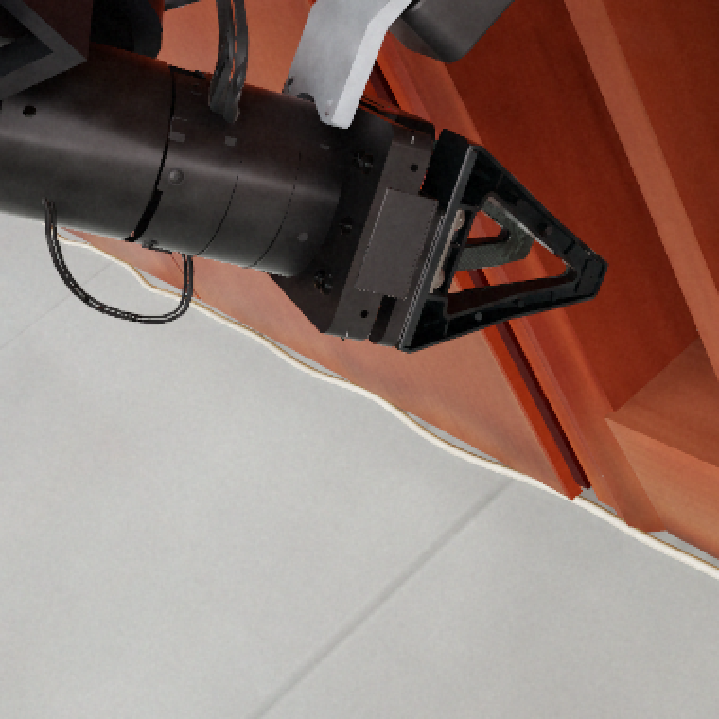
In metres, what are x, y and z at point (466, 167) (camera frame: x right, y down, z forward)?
(0.031, -0.056, 0.330)

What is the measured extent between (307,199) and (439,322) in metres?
0.060

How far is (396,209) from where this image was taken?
0.320 m

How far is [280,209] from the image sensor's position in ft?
1.089

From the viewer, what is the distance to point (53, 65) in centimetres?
27.7

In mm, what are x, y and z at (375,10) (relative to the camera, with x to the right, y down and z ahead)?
(5, -101, 321)

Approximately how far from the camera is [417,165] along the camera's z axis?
31.8cm

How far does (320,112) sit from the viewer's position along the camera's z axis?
33.9cm

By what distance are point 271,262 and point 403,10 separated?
0.086 metres

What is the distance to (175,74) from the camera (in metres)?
0.322

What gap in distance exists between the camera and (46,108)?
0.976 feet

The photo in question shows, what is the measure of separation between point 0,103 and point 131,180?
1.66 inches

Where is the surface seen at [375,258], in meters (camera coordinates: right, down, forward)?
(0.005, -0.029, 0.324)

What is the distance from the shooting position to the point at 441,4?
0.323 metres

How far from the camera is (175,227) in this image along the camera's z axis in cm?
32.8
